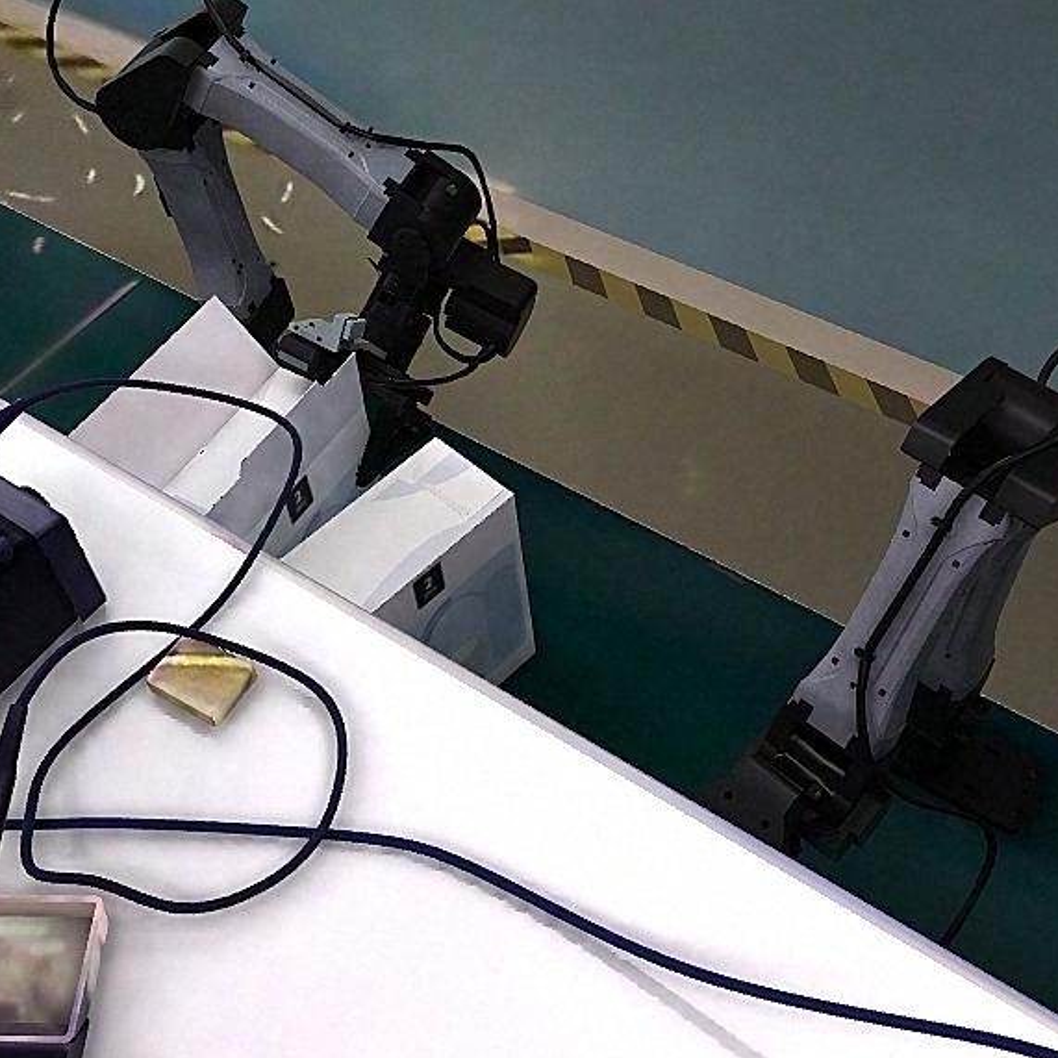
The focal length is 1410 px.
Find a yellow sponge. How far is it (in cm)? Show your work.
Position in the image: (188, 684)
Edges: (164, 657), (240, 700)
Apparent span = √((240 − 164)² + (700 − 657)²) = 87 px
True span ≈ 4.4 cm
Distance from the camera = focal length × true span ÷ apparent span = 1410 × 4.4 ÷ 87 = 71.3 cm
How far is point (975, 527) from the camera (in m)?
0.817
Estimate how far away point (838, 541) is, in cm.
215.0
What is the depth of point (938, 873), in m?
1.084
